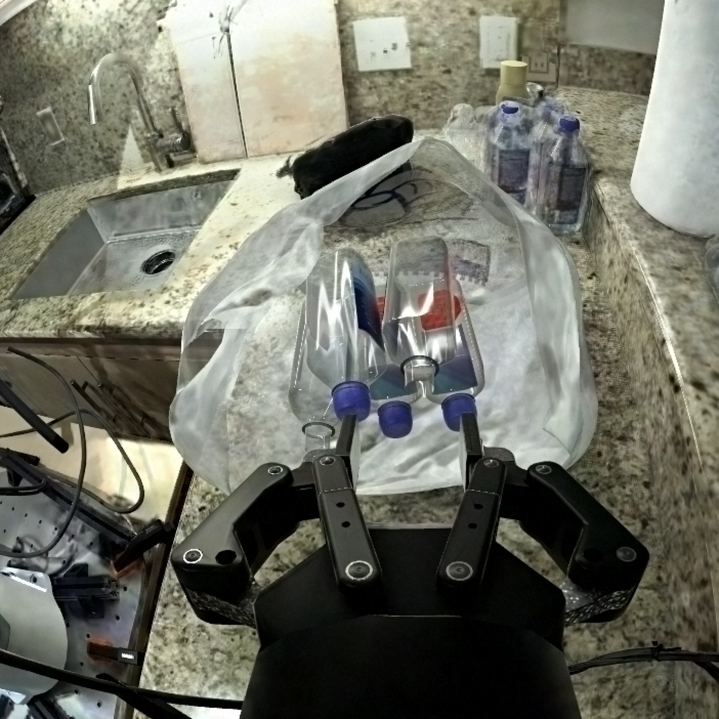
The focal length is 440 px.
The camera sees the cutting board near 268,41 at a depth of 74.4 centimetres.
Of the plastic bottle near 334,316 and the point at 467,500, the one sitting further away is the plastic bottle near 334,316.
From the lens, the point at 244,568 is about 11.2 centimetres away.
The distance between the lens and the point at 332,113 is 83.7 centimetres.
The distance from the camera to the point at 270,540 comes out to 15.1 centimetres.
